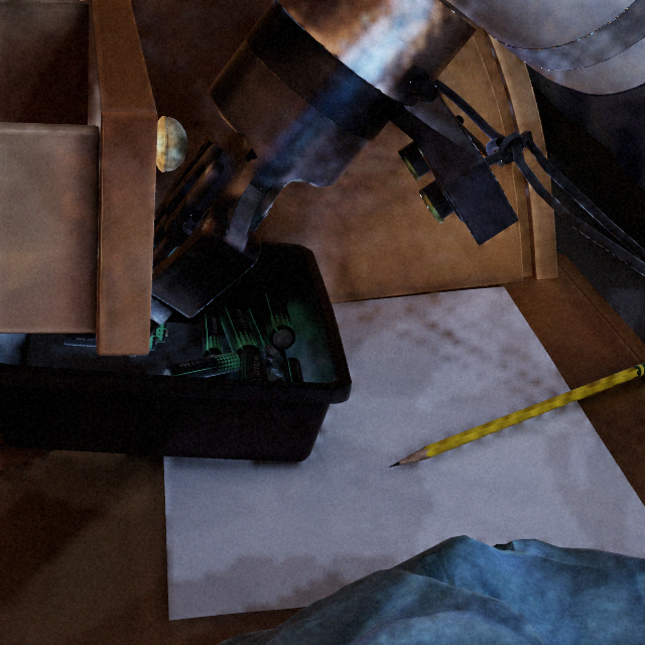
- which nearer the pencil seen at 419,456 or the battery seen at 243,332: The pencil.
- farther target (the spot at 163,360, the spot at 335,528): The spot at 163,360.
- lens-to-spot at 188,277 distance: 550 mm.
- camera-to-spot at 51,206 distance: 373 mm.
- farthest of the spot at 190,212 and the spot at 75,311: The spot at 190,212.
